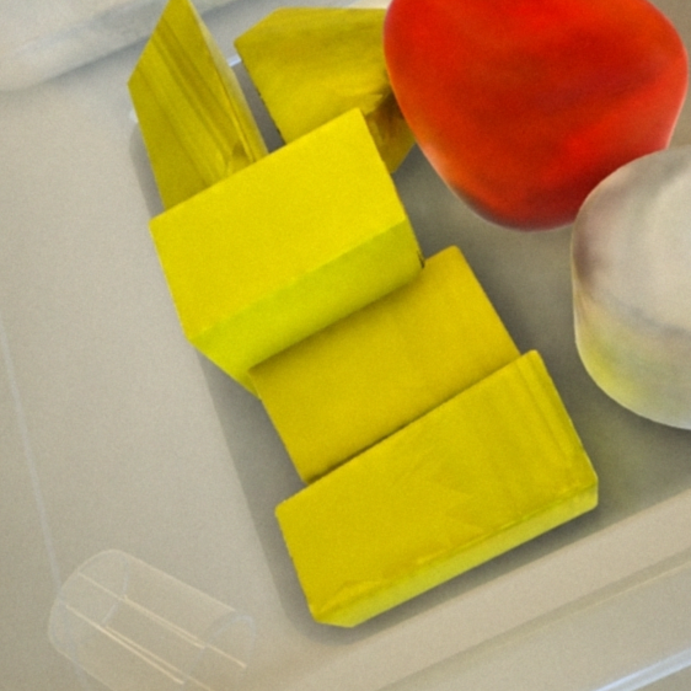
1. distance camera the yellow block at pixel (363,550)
Approx. 14.8 cm
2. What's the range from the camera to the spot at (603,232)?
Approx. 13.0 cm
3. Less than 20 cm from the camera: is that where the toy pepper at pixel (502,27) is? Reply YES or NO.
YES
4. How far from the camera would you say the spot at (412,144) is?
Approx. 20.2 cm
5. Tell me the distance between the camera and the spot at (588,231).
Approx. 13.0 cm
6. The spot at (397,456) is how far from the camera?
Approx. 15.3 cm
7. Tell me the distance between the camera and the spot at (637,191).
Approx. 13.0 cm
